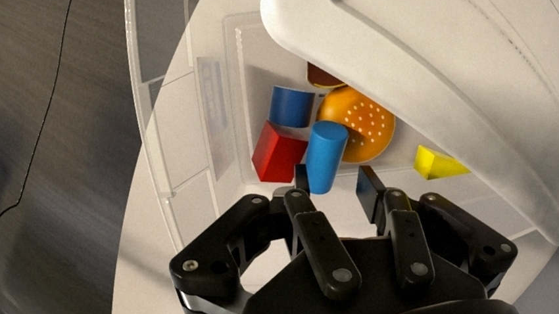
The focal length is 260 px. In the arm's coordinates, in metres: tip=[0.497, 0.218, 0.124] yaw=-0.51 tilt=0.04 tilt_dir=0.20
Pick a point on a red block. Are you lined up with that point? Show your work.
Red block: at (287, 146)
Going straight down, the gripper lands at: (324, 163)
Error right in the picture ≈ -0.028 m
Error up in the picture ≈ 0.011 m
Picture right, in the arm's axes = (cos(yaw), sin(yaw)) = (cos(-0.51), sin(-0.51)) = (0.873, -0.488)
Picture up, in the arm's axes = (-sin(yaw), cos(yaw)) = (0.488, 0.873)
Move = error right · picture right + error up · picture up = -0.028 · (0.873, -0.488) + 0.011 · (0.488, 0.873) = (-0.019, 0.023) m
Goal = tip + move = (0.497, 0.218) + (-0.019, 0.023) = (0.478, 0.241) m
Length of the move = √((-0.019)² + 0.023²) = 0.030 m
Lined up (within 0.02 m)? 0.030 ≥ 0.02, so no
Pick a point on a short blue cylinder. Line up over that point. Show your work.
Short blue cylinder: at (287, 104)
Going straight down, the gripper lands at: (324, 163)
Error right in the picture ≈ -0.029 m
Error up in the picture ≈ 0.041 m
Picture right, in the arm's axes = (cos(yaw), sin(yaw)) = (cos(-0.51), sin(-0.51)) = (0.873, -0.488)
Picture up, in the arm's axes = (-sin(yaw), cos(yaw)) = (0.488, 0.873)
Move = error right · picture right + error up · picture up = -0.029 · (0.873, -0.488) + 0.041 · (0.488, 0.873) = (-0.005, 0.050) m
Goal = tip + move = (0.497, 0.218) + (-0.005, 0.050) = (0.492, 0.268) m
Length of the move = √((-0.005)² + 0.050²) = 0.050 m
Lined up to begin with (within 0.02 m)? 0.050 ≥ 0.02, so no
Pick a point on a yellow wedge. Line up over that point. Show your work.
Yellow wedge: at (440, 165)
Going straight down, the gripper lands at: (324, 163)
Error right in the picture ≈ 0.110 m
Error up in the picture ≈ -0.007 m
Picture right, in the arm's axes = (cos(yaw), sin(yaw)) = (cos(-0.51), sin(-0.51)) = (0.873, -0.488)
Picture up, in the arm's axes = (-sin(yaw), cos(yaw)) = (0.488, 0.873)
Move = error right · picture right + error up · picture up = 0.110 · (0.873, -0.488) + (-0.007) · (0.488, 0.873) = (0.093, -0.060) m
Goal = tip + move = (0.497, 0.218) + (0.093, -0.060) = (0.590, 0.158) m
Length of the move = √(0.093² + (-0.060)²) = 0.111 m
Lined up to begin with (within 0.02 m)? 0.111 ≥ 0.02, so no
